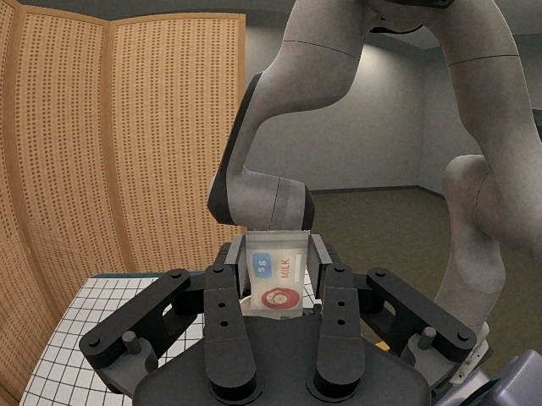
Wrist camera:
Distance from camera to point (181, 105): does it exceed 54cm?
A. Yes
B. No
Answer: A.
